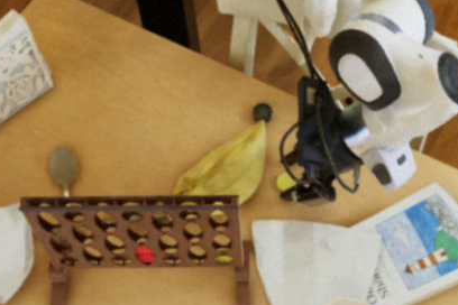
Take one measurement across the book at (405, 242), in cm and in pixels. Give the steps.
Real span ≈ 13.8 cm
Opposite edges: (387, 208), (433, 295)
Span in the image = √((433 − 387)² + (295 − 208)²) = 98 px
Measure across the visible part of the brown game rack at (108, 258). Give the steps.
Real span ≈ 28.4 cm
Opposite edges: (46, 253), (250, 252)
Span in the image = √((250 − 46)² + (253 − 252)²) = 204 px
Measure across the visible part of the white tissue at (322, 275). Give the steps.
Real span ≈ 16.2 cm
Opposite edges: (260, 275), (373, 275)
Span in the image = 373 − 260 = 113 px
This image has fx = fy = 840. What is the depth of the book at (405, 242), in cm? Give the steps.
Depth = focal length × real span / span in the image = 840 × 13.8 / 98 = 118.3 cm
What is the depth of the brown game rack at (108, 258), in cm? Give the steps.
Depth = focal length × real span / span in the image = 840 × 28.4 / 204 = 116.9 cm
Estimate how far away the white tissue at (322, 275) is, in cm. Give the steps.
Depth = focal length × real span / span in the image = 840 × 16.2 / 113 = 120.4 cm
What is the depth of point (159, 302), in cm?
118.6
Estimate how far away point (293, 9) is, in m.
1.333
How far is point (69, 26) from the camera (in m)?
1.451
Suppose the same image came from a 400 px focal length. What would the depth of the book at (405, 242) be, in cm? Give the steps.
Depth = focal length × real span / span in the image = 400 × 13.8 / 98 = 56.3 cm
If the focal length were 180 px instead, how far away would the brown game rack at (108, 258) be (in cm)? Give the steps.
Depth = focal length × real span / span in the image = 180 × 28.4 / 204 = 25.1 cm
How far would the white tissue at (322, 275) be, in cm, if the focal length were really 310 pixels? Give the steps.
Depth = focal length × real span / span in the image = 310 × 16.2 / 113 = 44.4 cm
